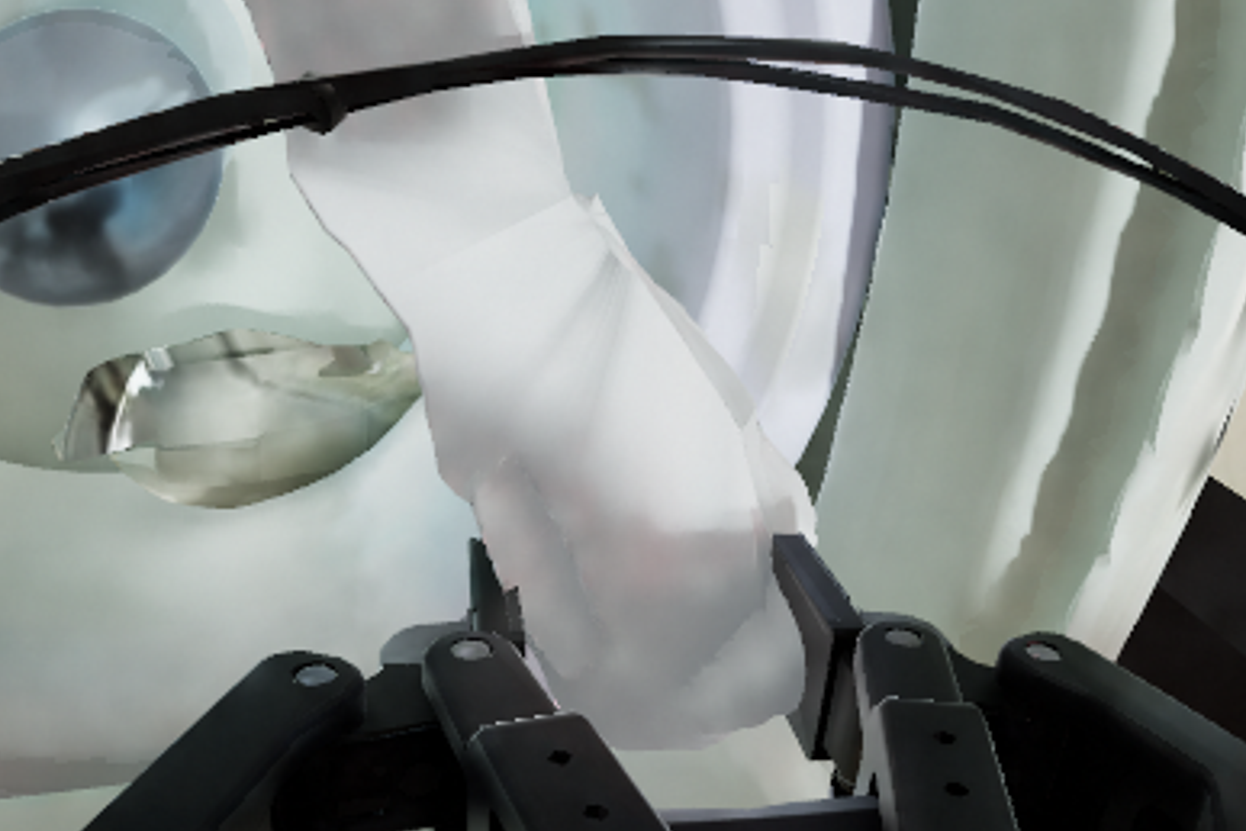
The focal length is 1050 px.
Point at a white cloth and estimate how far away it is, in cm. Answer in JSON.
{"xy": [603, 381], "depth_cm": 14.9}
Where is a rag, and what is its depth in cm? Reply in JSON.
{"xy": [226, 446], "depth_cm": 48.2}
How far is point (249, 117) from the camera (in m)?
0.09
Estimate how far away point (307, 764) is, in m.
0.12
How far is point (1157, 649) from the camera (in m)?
0.56
